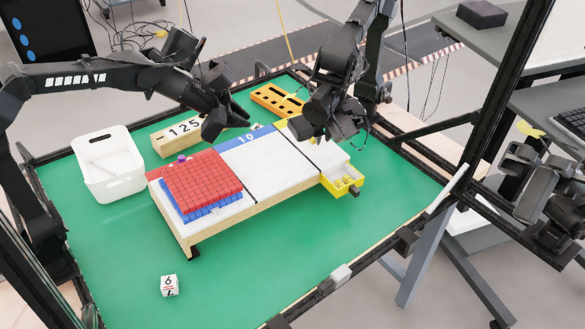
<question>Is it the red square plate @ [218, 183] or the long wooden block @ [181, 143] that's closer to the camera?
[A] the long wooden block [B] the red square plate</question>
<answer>[B] the red square plate</answer>
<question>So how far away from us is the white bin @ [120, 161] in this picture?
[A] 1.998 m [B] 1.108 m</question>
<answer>[B] 1.108 m</answer>
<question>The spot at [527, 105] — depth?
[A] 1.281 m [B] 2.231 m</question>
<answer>[A] 1.281 m</answer>
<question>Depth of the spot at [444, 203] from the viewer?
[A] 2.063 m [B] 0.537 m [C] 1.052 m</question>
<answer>[C] 1.052 m</answer>
